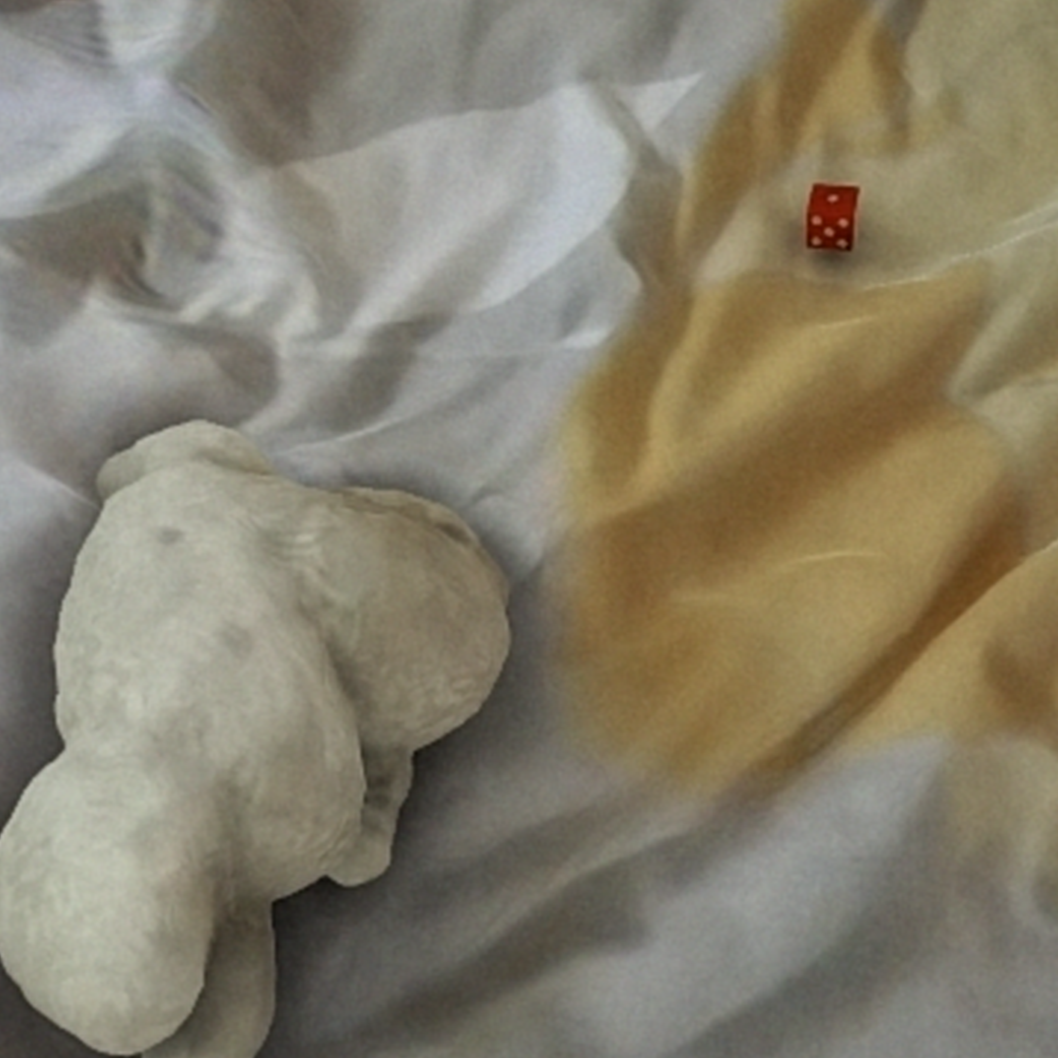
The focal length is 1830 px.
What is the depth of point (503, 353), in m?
0.551
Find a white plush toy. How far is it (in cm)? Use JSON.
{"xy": [125, 902], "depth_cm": 37.4}
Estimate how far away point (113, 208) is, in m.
0.549
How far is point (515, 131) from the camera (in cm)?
61.7
